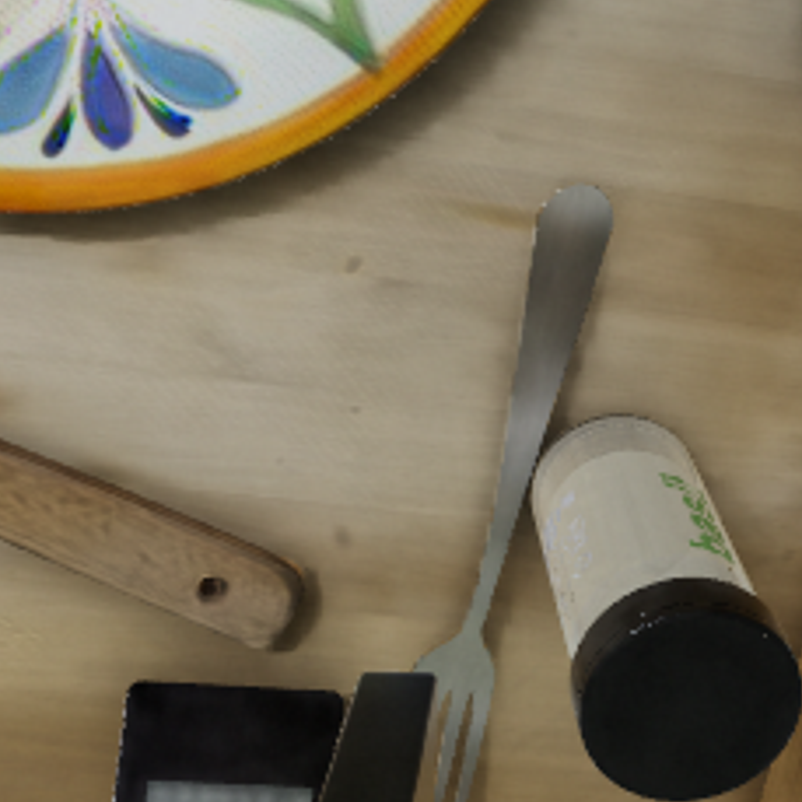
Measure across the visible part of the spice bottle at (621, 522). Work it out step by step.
Actual size ~ 4.4 cm
Endpoints: (542, 550), (706, 494)
Apparent size = sqrt((706 - 542)**2 + (550 - 494)**2) = 173 px
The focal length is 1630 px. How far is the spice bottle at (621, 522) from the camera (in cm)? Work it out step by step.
Depth = focal length * actual size / apparent size = 1630 * 4.4 / 173 = 41.5 cm
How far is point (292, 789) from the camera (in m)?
0.437
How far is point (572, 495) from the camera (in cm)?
41.4
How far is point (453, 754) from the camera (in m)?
0.475
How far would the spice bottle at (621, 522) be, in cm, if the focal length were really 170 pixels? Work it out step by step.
Depth = focal length * actual size / apparent size = 170 * 4.4 / 173 = 4.3 cm
